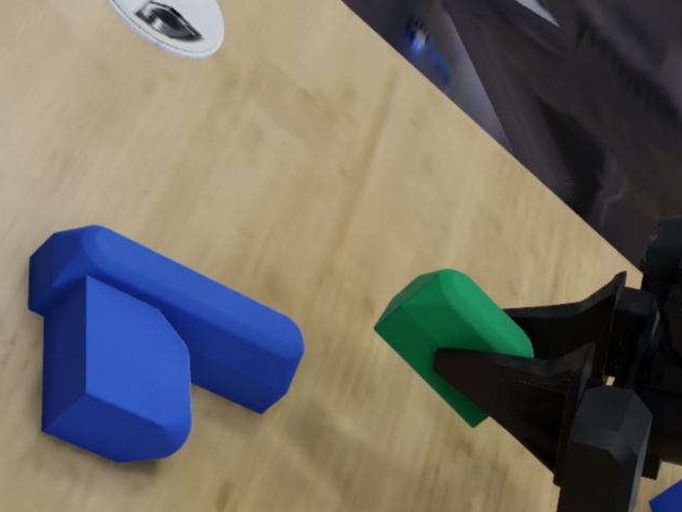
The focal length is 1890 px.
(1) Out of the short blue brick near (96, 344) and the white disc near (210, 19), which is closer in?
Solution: short blue brick
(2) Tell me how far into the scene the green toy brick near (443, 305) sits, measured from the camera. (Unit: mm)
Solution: 826
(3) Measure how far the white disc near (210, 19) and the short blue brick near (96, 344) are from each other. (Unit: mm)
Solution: 322
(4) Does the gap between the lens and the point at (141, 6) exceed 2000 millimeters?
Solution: no
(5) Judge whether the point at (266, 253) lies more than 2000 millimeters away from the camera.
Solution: no
